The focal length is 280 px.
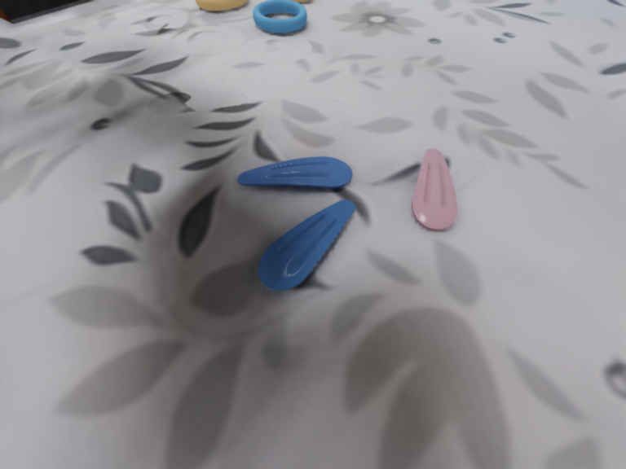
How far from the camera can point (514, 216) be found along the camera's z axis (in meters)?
0.105

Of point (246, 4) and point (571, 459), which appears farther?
point (246, 4)

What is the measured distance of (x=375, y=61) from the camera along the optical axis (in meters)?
0.172

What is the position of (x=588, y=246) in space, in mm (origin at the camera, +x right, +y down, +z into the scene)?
(96, 4, 98)

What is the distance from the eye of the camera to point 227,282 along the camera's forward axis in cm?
8.8

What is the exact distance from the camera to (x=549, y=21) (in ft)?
0.694

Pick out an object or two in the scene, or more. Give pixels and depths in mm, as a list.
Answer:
- blue ring (296, 23): 189 mm
- blue hair clip (290, 260): 88 mm
- pink hair clip (433, 171): 111 mm

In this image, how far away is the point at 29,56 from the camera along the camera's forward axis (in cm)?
16.9

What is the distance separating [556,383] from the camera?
7.3 centimetres

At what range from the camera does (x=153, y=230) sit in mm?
99

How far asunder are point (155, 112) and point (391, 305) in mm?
141

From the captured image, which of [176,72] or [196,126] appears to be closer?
[196,126]

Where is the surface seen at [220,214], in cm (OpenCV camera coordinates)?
(-3.4, -0.7, 10.3)

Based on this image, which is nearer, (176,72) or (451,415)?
(451,415)

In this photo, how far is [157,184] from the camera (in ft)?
0.365

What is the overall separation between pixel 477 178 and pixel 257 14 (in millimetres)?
182

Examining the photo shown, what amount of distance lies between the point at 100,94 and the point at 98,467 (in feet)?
0.540
